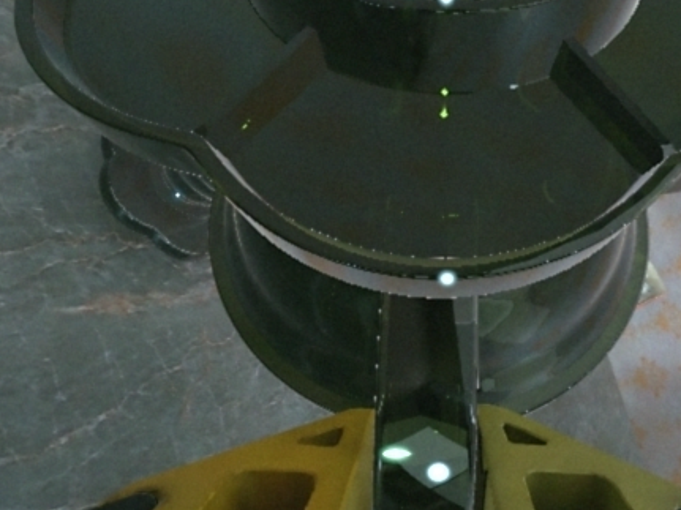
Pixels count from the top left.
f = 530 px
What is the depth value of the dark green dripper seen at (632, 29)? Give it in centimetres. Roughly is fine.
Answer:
5
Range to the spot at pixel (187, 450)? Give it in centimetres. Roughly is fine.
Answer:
28
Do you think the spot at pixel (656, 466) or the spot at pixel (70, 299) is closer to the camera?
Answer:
spot at pixel (70, 299)
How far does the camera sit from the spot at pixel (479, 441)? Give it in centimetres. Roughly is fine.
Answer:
7
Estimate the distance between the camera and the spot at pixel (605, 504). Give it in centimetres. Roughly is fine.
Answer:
6
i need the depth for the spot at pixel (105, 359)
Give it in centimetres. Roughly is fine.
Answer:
27
